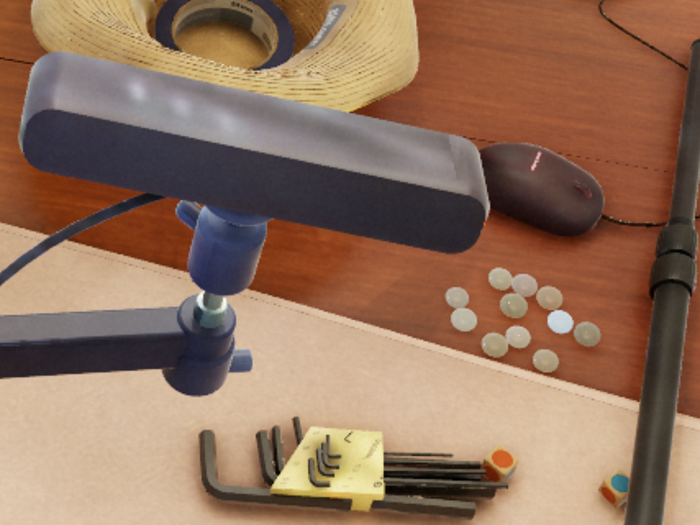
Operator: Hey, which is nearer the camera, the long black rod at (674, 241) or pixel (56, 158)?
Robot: Pixel (56, 158)
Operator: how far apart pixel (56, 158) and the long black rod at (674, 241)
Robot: 75.7 cm
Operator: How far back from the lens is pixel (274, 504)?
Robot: 110.8 cm
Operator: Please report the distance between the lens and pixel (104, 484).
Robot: 110.4 cm
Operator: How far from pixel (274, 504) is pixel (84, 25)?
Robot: 35.4 cm
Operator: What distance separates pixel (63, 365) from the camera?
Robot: 70.2 cm
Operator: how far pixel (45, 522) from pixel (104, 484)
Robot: 4.7 cm
